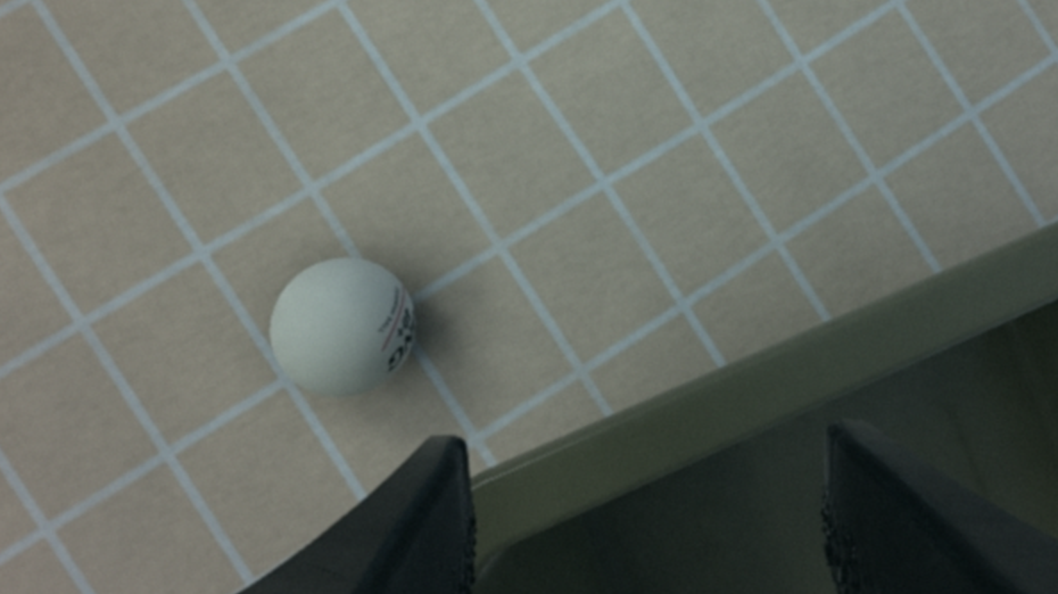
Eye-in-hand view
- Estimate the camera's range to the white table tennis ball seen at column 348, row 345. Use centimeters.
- The camera is 20.4 cm from the white table tennis ball seen at column 348, row 345.
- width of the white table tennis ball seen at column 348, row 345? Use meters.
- roughly 0.039 m
